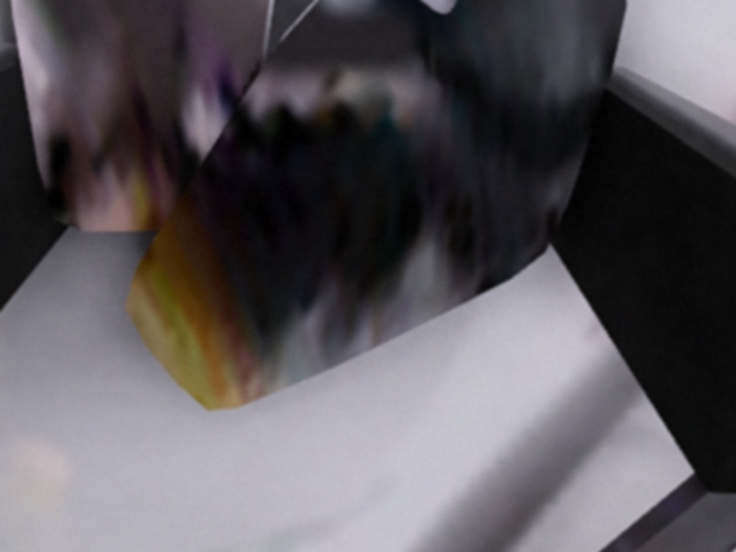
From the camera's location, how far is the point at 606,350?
117 millimetres

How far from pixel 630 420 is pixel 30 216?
115mm

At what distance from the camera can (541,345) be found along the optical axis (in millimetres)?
116

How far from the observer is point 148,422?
0.12 meters

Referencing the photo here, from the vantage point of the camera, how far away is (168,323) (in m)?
0.10

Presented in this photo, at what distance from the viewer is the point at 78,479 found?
0.13 m

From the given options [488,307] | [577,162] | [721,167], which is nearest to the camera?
[721,167]

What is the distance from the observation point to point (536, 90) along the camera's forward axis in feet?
0.26

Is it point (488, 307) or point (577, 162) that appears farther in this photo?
point (488, 307)

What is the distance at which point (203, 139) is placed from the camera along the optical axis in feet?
0.27

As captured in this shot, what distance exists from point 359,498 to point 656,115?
97 mm

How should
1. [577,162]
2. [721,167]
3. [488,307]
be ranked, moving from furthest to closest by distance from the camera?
[488,307] → [577,162] → [721,167]

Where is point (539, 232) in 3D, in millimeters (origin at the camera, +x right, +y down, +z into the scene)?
(26, -7, 92)

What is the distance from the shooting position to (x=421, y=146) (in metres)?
0.08

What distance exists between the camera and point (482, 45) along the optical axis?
2.97 inches

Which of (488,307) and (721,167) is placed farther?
(488,307)

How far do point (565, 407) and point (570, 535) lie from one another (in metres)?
0.04

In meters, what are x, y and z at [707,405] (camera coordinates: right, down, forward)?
(0.033, 0.012, 0.061)

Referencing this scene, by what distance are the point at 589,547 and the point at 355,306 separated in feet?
0.30

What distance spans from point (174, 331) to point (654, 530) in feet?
0.28

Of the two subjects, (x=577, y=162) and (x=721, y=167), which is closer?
(x=721, y=167)

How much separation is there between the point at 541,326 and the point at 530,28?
2.24 inches

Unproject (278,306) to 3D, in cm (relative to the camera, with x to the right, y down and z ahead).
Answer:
(-1.4, 0.4, 9.4)
